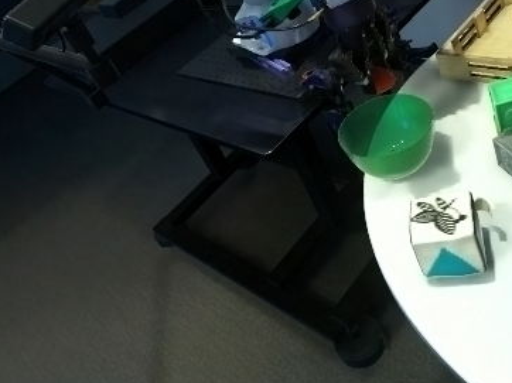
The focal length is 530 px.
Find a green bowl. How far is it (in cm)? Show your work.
Pixel: (375, 127)
Edges: (338, 136), (432, 136)
Size in pixels = 432 − 338 = 94 px
True size ≈ 15.2 cm
Distance = focal length × true size ÷ size in pixels = 530 × 15.2 ÷ 94 = 85.7 cm
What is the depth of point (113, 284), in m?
2.053
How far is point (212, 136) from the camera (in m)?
1.094
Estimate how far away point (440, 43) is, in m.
2.257
